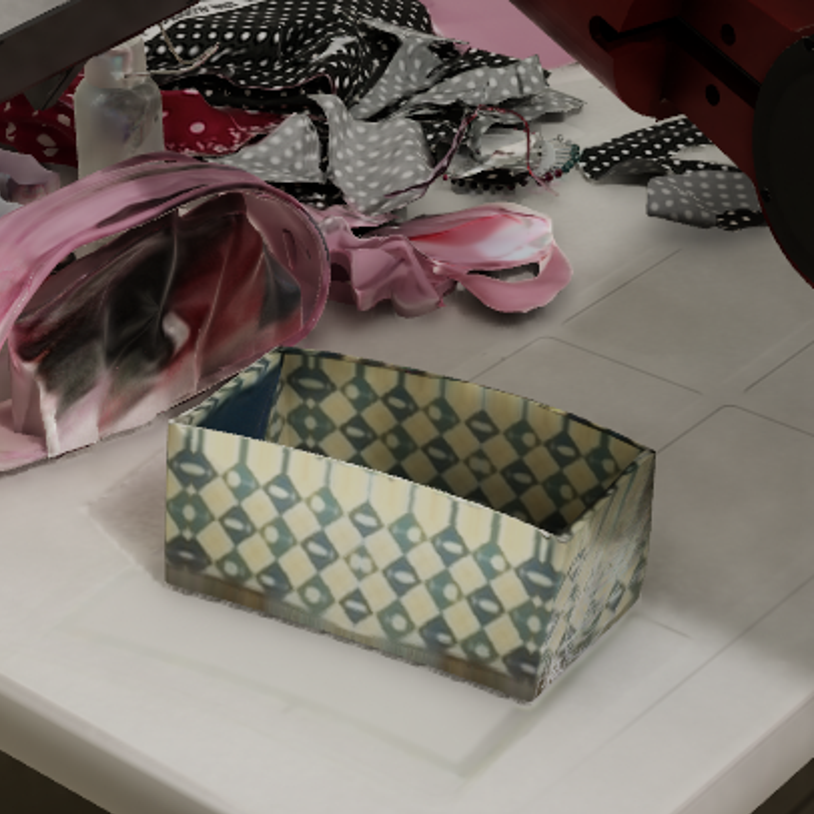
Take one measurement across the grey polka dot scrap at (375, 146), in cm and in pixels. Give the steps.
Real size ≈ 4.7 cm
Opposite edges: (328, 159), (426, 134)
Size in the image = √((426 − 328)² + (159 − 134)²) = 101 px
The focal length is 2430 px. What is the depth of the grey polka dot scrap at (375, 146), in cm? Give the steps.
Distance = focal length × real size ÷ size in the image = 2430 × 4.7 ÷ 101 = 113.1 cm
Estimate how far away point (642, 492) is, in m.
0.804
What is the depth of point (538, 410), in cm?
82.8
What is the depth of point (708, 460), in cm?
91.8
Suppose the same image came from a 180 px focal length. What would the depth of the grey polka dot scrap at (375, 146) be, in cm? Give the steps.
Distance = focal length × real size ÷ size in the image = 180 × 4.7 ÷ 101 = 8.4 cm
